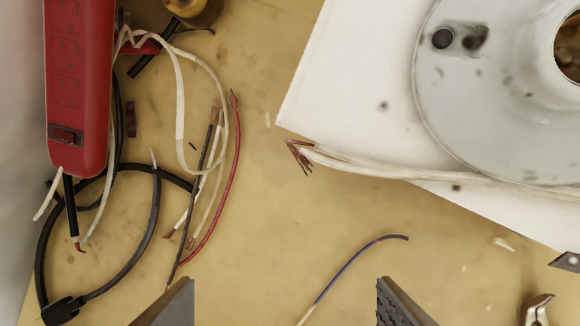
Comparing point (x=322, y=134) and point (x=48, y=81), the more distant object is point (x=48, y=81).
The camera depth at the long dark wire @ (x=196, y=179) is 0.287 metres.
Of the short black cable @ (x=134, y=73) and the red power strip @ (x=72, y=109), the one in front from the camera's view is the red power strip.
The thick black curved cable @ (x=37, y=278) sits 0.356 metres from the camera.
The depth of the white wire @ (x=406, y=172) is 0.152 metres.
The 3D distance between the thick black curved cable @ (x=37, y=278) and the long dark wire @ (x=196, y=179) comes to 0.259 metres.
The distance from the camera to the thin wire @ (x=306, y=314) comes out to 0.287 metres.
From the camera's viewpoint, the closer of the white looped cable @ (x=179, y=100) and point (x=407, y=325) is point (x=407, y=325).
